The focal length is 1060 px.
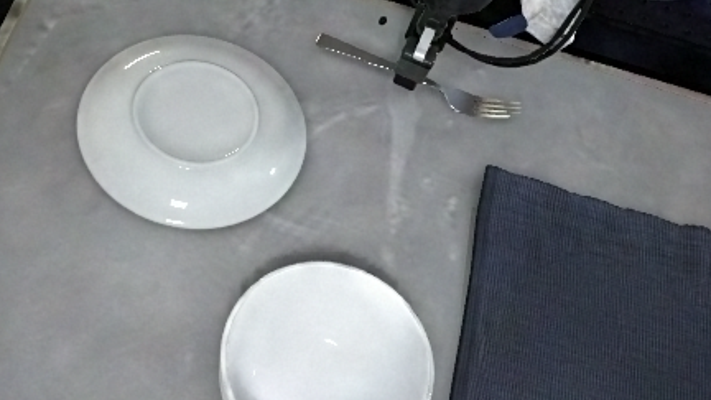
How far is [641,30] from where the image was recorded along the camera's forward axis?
1117 mm

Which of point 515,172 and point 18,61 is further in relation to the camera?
point 515,172

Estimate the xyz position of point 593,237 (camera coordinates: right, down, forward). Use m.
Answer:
(0.210, 0.033, 0.946)

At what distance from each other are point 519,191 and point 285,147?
0.213 metres

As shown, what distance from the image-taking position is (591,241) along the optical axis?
3.097 ft

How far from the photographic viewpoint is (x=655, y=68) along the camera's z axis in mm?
1105

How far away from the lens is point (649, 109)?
3.414 feet

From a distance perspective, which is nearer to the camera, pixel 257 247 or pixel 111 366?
pixel 111 366

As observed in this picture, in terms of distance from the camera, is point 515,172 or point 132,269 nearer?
point 132,269

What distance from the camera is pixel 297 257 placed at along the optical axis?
0.874 m

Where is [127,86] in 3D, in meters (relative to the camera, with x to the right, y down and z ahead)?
(-0.193, -0.096, 0.893)

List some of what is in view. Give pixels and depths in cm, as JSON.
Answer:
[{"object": "white plate", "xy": [198, 165], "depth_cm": 86.6}, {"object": "white bowl", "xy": [351, 390], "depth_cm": 82.1}, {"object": "fork", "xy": [463, 102], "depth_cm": 99.1}]

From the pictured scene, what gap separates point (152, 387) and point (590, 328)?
0.364 metres

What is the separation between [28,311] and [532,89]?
0.507 meters

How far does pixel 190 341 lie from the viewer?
81.8cm

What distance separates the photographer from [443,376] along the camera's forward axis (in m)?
0.852

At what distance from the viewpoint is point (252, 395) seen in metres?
0.799

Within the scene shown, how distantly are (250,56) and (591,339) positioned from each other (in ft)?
1.259
